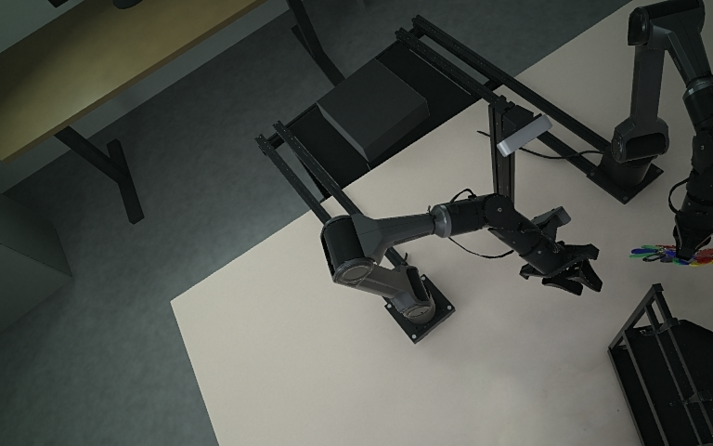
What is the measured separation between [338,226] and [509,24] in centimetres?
214.6

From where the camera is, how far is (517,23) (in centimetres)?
246.4

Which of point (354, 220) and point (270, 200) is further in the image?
point (270, 200)

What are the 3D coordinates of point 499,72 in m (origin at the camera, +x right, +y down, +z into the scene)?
(0.415, -0.434, 1.398)

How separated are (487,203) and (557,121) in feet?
2.071

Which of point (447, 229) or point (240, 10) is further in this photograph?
point (240, 10)

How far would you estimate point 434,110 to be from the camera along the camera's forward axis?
143.2 cm

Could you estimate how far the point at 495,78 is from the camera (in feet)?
4.593

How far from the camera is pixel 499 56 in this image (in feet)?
7.875

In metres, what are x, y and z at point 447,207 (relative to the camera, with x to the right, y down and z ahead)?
(0.148, -0.025, 0.784)

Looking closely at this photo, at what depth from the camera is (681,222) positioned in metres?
0.832

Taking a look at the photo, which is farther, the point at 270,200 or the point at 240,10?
the point at 270,200

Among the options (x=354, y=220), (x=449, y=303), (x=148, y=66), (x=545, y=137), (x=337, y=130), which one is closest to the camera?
(x=354, y=220)

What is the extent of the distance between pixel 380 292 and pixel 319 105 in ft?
2.479

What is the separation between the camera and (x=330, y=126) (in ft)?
4.972

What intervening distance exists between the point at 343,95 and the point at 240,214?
113.1 cm

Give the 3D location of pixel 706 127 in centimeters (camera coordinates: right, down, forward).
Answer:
(53.1, -14.5, 73.4)

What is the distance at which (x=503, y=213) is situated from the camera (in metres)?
0.793

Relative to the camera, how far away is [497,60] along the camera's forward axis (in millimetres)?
2392

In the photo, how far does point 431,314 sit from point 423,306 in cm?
12.0

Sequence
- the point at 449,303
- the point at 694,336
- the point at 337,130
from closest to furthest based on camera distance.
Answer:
the point at 694,336, the point at 449,303, the point at 337,130

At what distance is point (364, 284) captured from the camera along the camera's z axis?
2.857 feet

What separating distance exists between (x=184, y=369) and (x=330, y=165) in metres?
1.235
